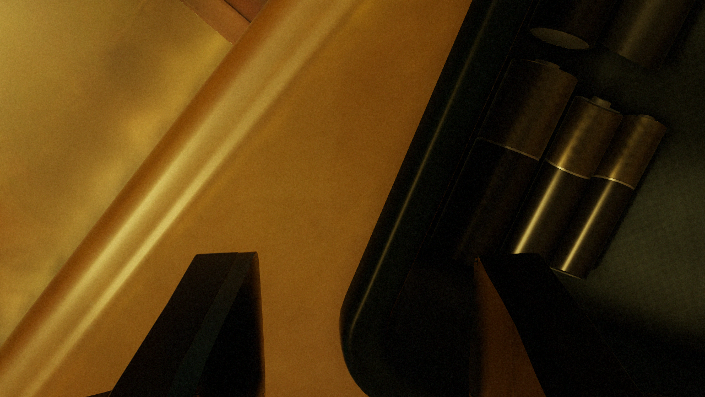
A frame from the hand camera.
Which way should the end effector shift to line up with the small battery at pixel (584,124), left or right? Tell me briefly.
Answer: To grasp the small battery at pixel (584,124), the jaws have to slide right.
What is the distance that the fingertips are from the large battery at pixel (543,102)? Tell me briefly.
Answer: The large battery at pixel (543,102) sits 90 mm from the gripper's fingertips.
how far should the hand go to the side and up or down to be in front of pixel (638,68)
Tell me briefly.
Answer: To point right at pixel (638,68), I need to shift 66 mm right and 19 mm up.
